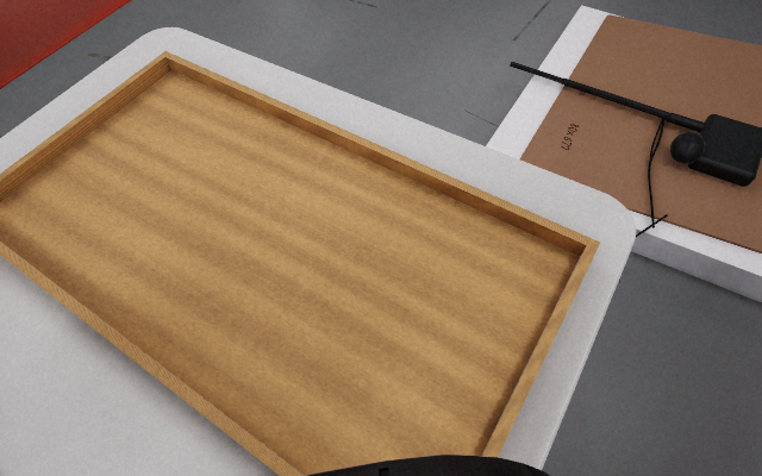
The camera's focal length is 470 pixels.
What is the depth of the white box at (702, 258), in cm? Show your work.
Actual size ≈ 11.1 cm
Endpoints: (695, 277), (711, 237)
Apparent size = sqrt((711 - 695)^2 + (277 - 237)^2) = 43 px
Depth = focal length * actual size / apparent size = 470 * 11.1 / 43 = 121.3 cm
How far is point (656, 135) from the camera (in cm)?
131.4
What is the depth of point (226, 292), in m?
0.377
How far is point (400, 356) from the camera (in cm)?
34.1
